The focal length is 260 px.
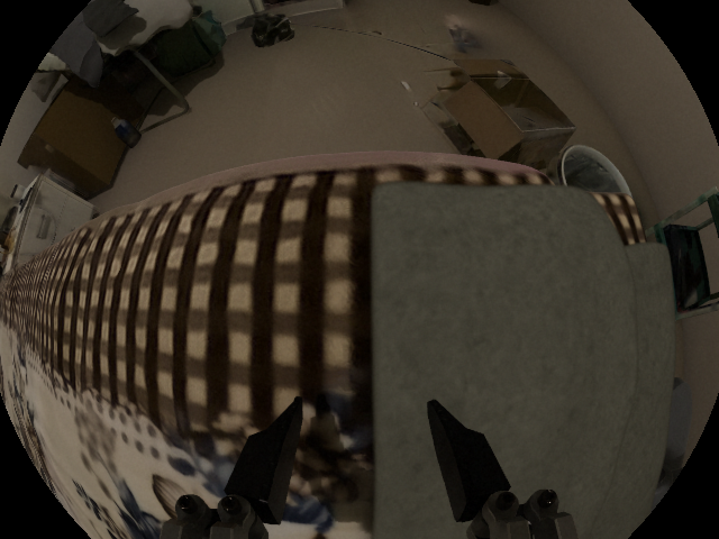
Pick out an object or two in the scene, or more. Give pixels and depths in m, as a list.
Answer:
- small carton (495, 128): 0.568 m

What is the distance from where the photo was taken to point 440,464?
78 millimetres

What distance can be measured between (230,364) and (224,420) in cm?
3.7

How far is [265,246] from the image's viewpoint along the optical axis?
15.8 cm

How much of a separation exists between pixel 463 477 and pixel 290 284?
12.9 cm

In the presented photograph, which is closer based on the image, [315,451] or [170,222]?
[315,451]

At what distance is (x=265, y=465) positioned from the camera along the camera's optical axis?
62 mm

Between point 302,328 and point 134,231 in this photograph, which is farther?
point 134,231

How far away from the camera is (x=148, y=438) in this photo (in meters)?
0.123

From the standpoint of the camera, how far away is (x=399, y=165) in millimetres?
179

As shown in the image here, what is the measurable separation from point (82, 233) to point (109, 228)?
2.97 inches

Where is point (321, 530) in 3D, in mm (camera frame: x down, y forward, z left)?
(167, 107, 24)

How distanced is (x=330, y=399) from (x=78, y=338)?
0.893 ft

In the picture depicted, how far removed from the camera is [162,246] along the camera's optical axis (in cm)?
16.6

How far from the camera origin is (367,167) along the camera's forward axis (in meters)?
0.180

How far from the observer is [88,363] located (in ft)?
0.460

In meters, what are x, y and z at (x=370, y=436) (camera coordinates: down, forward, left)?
(0.092, 0.124, -0.006)

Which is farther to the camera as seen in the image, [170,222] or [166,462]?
[170,222]
